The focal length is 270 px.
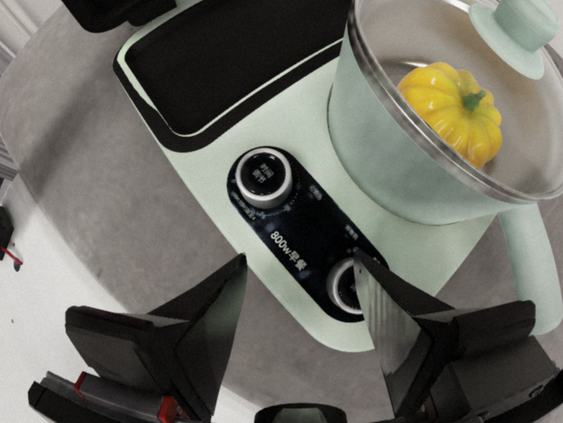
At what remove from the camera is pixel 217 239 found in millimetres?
224

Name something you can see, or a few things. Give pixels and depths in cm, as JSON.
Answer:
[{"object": "clear lid", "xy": [476, 105], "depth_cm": 7.5}, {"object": "green small pot", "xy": [369, 144], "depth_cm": 12.4}]

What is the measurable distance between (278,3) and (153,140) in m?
0.189

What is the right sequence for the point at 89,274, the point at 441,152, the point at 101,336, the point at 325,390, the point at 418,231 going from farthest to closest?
the point at 89,274, the point at 325,390, the point at 418,231, the point at 441,152, the point at 101,336

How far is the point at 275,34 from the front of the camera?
208 millimetres

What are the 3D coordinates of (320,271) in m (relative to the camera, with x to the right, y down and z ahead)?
(0.024, 0.037, 0.162)

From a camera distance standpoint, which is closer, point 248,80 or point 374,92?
point 374,92

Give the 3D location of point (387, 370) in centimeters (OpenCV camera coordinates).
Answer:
(3.8, 6.0, 8.2)

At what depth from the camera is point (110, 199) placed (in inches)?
9.16

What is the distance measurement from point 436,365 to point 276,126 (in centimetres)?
16.7

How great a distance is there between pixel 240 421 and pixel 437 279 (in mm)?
208

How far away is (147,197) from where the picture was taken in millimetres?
232

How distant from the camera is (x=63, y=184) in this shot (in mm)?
238

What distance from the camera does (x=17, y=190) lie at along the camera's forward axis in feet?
0.783

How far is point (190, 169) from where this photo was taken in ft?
0.578

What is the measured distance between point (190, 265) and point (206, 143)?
0.106 metres

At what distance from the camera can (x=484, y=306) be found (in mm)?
204
